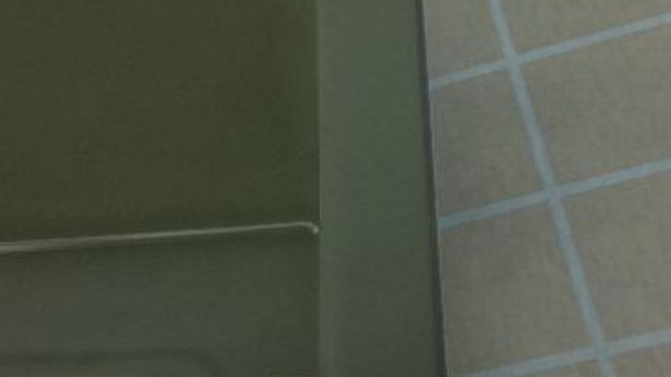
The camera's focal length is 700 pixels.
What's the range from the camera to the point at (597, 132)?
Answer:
~0.191 meters
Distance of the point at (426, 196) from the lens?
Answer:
~0.089 meters
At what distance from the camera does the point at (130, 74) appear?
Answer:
~0.147 meters
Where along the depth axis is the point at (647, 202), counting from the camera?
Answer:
~0.182 meters
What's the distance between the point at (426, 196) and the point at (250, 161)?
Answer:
~0.086 meters
